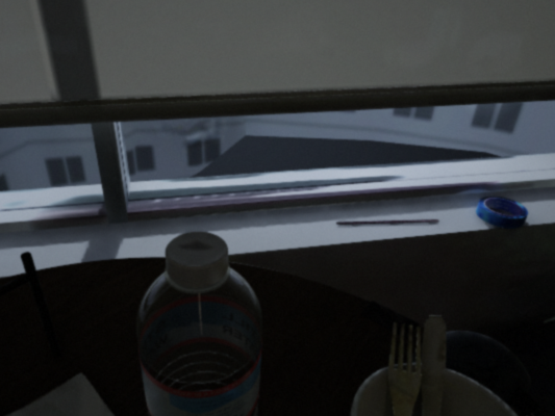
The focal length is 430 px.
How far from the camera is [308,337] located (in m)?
0.412

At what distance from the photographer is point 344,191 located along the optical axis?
1.019 meters

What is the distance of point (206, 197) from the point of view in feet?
3.167

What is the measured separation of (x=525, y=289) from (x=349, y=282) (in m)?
0.470

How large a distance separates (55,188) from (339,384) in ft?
2.762

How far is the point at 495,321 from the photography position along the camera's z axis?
3.729 feet

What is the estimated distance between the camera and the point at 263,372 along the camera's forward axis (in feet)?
1.227

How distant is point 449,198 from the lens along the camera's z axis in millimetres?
1070

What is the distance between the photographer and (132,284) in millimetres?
457

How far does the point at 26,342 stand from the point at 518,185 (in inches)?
44.05

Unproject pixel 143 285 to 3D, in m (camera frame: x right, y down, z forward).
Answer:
(-0.146, 0.084, 0.457)

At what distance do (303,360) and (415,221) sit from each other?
649mm

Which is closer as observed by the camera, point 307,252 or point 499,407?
point 499,407

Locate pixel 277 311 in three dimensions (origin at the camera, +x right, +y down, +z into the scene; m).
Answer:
(-0.001, 0.105, 0.439)

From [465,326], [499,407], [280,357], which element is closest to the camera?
[499,407]

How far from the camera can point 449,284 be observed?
1021mm

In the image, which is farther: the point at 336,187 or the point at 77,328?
the point at 336,187
